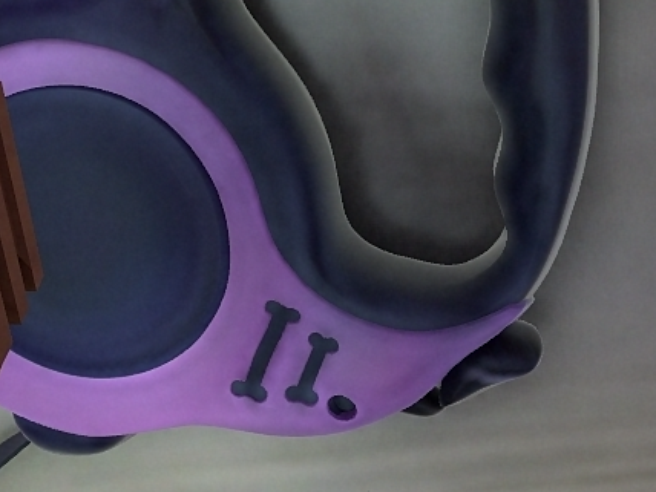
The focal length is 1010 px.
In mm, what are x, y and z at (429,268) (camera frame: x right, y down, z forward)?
(18, 4, 175)

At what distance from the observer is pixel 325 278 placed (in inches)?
6.27

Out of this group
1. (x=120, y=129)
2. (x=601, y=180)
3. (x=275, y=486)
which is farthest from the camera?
(x=275, y=486)

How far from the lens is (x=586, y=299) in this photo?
7.24 inches

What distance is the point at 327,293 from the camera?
0.524ft

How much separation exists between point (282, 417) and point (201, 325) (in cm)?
2.1

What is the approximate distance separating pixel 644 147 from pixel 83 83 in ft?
0.309

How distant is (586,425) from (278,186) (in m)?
0.081

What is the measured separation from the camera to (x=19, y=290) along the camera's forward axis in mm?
73

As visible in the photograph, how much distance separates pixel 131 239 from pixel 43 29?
0.034 m

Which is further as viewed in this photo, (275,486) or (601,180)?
(275,486)

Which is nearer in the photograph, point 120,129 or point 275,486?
point 120,129

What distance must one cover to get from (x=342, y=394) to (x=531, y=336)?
0.111 feet

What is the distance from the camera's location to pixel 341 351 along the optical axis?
0.162m

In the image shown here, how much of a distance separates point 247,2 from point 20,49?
4.1cm

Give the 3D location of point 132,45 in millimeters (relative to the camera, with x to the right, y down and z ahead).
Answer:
(-29, -30, 152)

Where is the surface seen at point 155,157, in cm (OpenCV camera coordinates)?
(-2.6, -1.3, 15.5)

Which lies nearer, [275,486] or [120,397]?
[120,397]

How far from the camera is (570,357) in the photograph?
188 mm

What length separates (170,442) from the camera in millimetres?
206

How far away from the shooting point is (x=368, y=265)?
168 mm

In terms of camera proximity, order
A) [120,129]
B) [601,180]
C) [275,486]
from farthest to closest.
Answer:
[275,486]
[601,180]
[120,129]

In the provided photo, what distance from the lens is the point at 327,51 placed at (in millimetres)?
177
